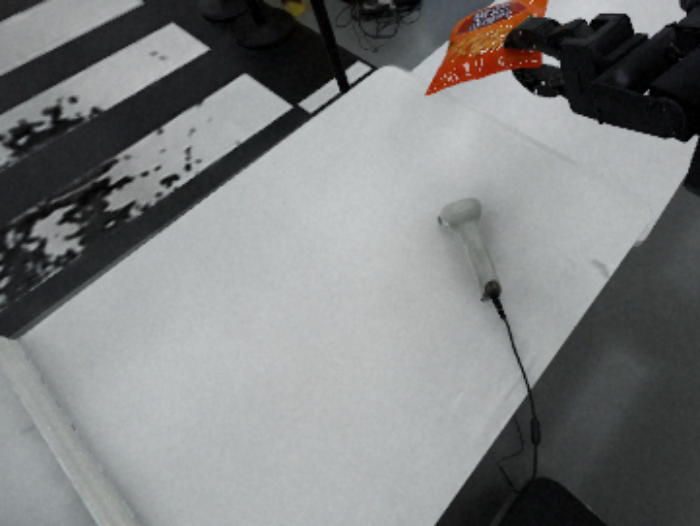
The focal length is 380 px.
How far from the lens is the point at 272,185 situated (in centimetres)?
71.5

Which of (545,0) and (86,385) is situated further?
(86,385)

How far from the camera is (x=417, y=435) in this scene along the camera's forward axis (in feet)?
1.541

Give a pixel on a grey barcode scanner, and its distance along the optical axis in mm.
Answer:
(456, 218), 504 mm

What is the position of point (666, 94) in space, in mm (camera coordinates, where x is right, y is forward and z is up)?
(244, 243, 131)

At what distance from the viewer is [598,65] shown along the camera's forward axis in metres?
0.313

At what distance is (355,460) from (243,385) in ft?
0.600

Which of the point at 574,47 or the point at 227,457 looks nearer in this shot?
the point at 574,47

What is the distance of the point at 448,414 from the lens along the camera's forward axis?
1.539ft

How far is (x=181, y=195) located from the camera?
1.844 m

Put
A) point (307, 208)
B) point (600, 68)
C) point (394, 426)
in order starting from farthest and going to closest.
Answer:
point (307, 208), point (394, 426), point (600, 68)

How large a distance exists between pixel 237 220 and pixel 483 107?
51.7 cm

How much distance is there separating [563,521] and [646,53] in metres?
0.897

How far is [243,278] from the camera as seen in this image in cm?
64.1

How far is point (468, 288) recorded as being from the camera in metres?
0.534

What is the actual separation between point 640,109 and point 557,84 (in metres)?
0.155

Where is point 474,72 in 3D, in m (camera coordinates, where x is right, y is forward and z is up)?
(0.170, 0.480, 0.255)

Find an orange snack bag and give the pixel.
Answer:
(489, 30)

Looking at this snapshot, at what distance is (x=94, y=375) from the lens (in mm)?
630
